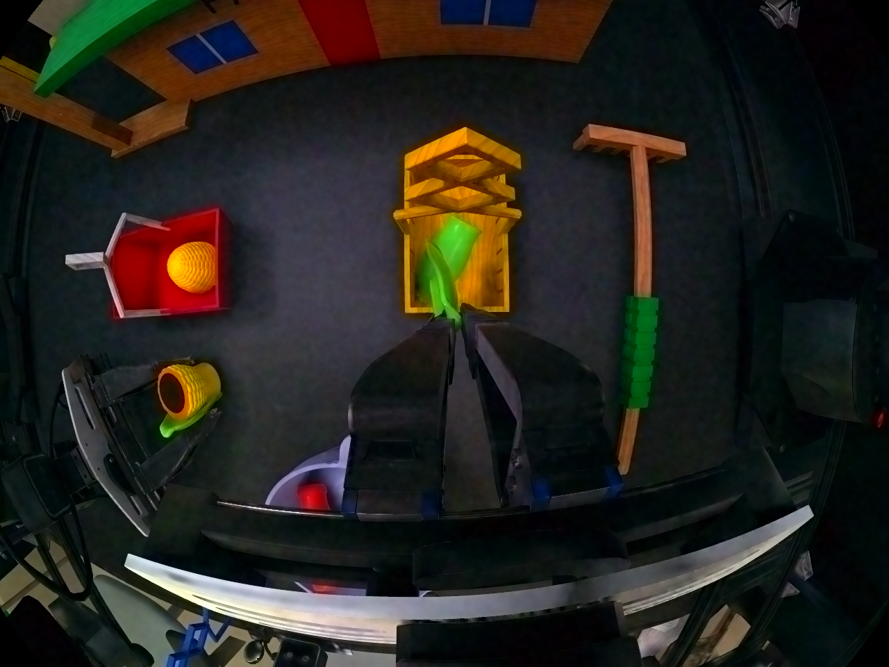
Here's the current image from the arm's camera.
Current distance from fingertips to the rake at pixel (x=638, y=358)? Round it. 14 centimeters.
